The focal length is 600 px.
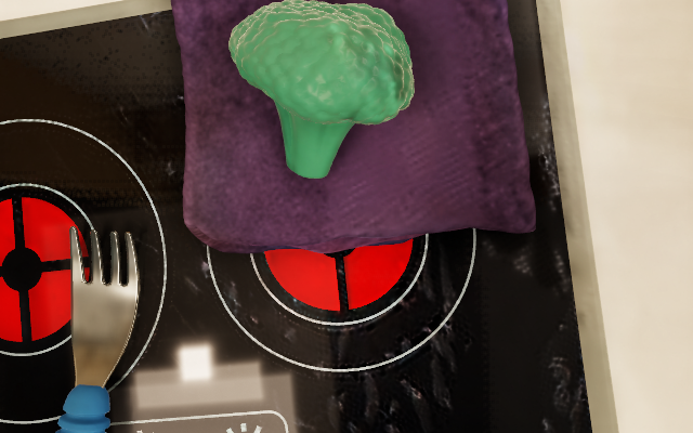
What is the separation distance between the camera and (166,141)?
209mm

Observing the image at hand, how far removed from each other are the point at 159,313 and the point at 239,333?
0.096 ft

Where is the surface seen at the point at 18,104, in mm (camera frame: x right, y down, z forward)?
(-118, -41, 217)

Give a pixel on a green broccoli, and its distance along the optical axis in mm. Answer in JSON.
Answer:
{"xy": [343, 78], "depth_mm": 139}

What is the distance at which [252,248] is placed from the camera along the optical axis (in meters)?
0.198

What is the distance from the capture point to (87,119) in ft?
0.699

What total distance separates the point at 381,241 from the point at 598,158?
76mm

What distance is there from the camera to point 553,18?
195 mm

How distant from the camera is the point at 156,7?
212 mm

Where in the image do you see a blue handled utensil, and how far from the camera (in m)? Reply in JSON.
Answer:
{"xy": [108, 309], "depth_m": 0.207}

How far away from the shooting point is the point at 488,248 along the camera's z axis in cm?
19.4

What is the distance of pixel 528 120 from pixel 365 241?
2.62 inches

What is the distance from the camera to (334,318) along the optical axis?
7.84 inches

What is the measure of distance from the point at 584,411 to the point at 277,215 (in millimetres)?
114

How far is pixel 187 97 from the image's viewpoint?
189mm

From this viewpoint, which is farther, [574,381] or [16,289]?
[16,289]

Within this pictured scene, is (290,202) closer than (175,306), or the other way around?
(290,202)

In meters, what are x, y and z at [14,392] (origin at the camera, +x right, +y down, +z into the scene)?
(-0.117, 0.062, 0.212)
